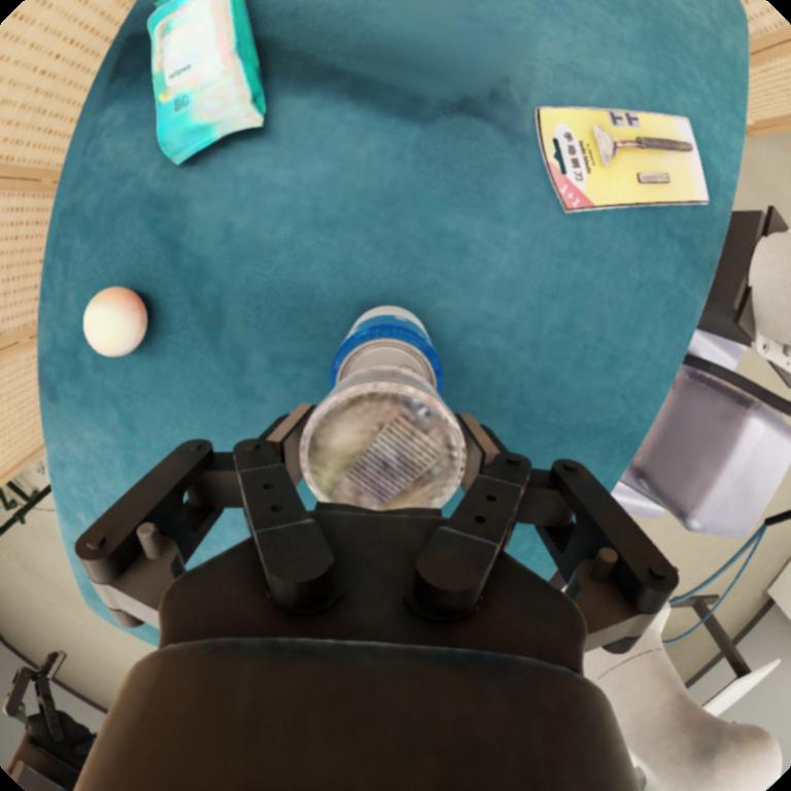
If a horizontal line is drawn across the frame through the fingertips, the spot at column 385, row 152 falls above it.
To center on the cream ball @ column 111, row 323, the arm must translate left.
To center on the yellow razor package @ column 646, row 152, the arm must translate right.
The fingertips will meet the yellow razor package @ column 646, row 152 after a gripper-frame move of 0.240 m to the right, 0.196 m up and 0.167 m forward.
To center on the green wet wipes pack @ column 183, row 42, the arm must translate left.
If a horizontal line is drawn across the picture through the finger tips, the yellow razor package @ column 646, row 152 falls above it.
